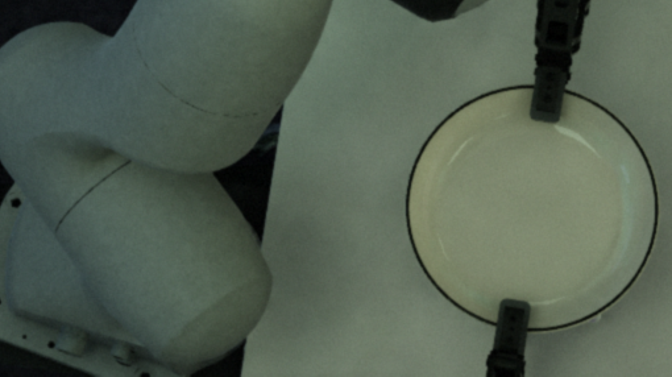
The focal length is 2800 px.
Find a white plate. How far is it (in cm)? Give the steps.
Location: (486, 186)
Opposite edges: (404, 193), (658, 224)
Size in the image = sqrt((658 - 404)^2 + (224 - 193)^2) = 256 px
True size: about 18.4 cm
Depth = focal length * true size / size in the image = 2800 * 18.4 / 256 = 201.2 cm
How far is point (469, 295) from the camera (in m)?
2.017
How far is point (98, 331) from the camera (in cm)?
211.1
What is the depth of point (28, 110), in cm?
182.7
